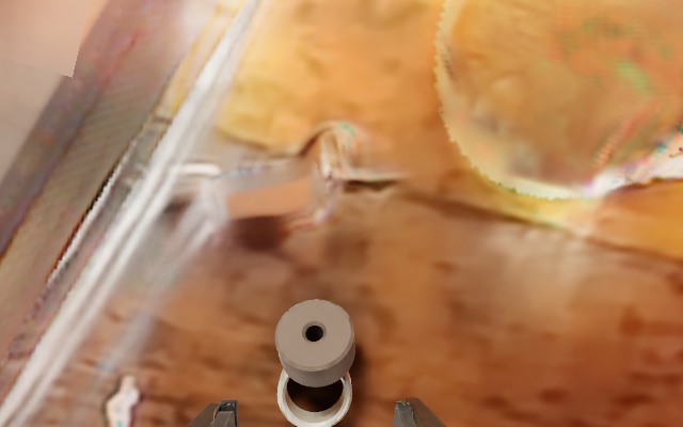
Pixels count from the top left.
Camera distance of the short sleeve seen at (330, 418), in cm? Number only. 11.9
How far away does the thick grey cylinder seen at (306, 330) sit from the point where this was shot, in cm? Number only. 11.3
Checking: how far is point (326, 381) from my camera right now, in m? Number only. 0.110
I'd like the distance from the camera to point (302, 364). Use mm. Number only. 106
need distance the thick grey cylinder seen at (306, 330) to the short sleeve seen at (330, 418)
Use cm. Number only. 2.4
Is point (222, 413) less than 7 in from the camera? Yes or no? Yes.
